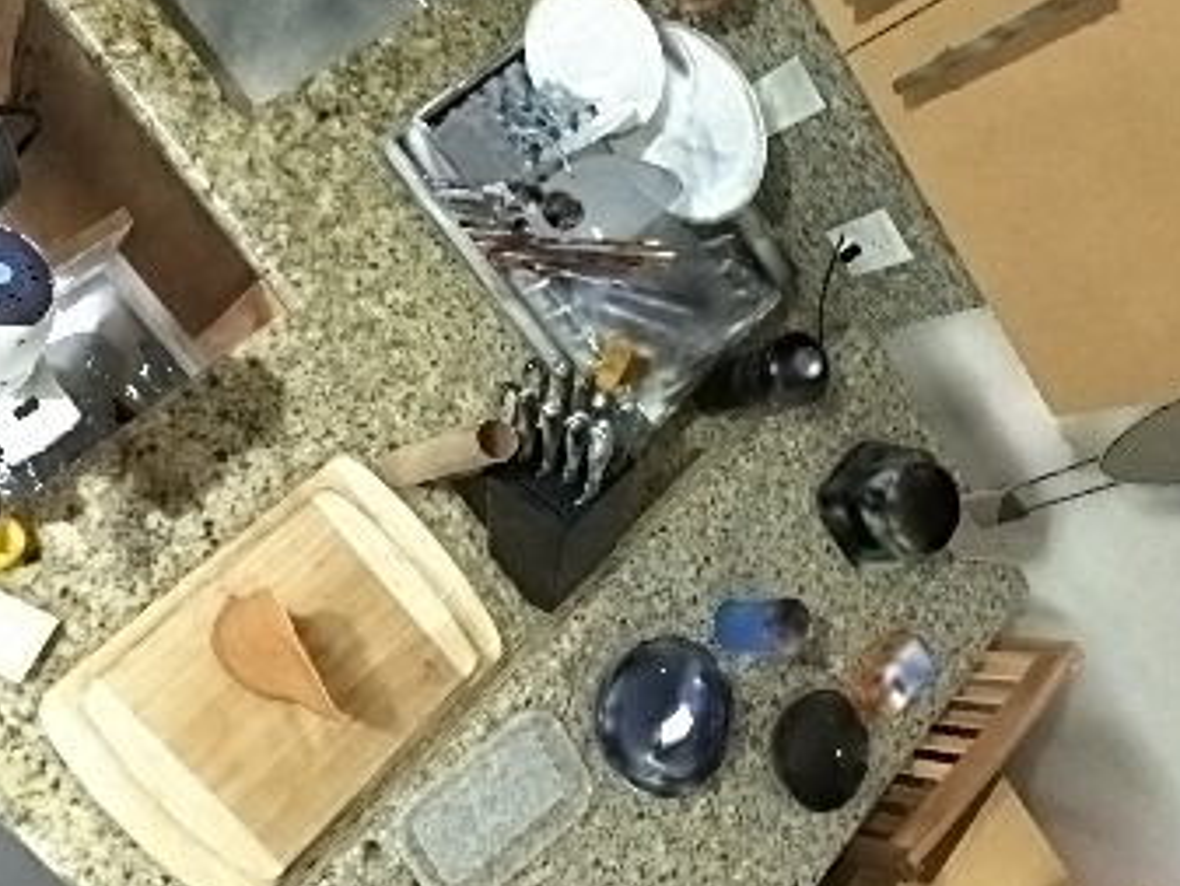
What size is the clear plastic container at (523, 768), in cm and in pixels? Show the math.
Physical size ~ 22.1 cm
Edges: (415, 875), (574, 748)
Size in pixels = sqrt((574 - 415)**2 + (875 - 748)**2) = 203 px
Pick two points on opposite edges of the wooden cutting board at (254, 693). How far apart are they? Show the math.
Physical size ~ 45.0 cm
Edges: (119, 829), (423, 525)
Size in pixels = sqrt((423 - 119)**2 + (829 - 525)**2) = 430 px
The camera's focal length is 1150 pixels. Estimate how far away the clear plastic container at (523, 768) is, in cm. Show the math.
Distance = focal length * physical size / size in pixels = 1150 * 22.1 / 203 = 125.2 cm
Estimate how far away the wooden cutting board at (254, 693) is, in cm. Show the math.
Distance = focal length * physical size / size in pixels = 1150 * 45.0 / 430 = 120.3 cm
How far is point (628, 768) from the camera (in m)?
1.353
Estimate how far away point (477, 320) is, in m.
1.438
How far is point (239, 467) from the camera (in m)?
1.270
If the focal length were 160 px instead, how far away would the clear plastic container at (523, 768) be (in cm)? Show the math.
Distance = focal length * physical size / size in pixels = 160 * 22.1 / 203 = 17.4 cm
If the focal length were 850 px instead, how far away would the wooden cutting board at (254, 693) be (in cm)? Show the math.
Distance = focal length * physical size / size in pixels = 850 * 45.0 / 430 = 89.0 cm
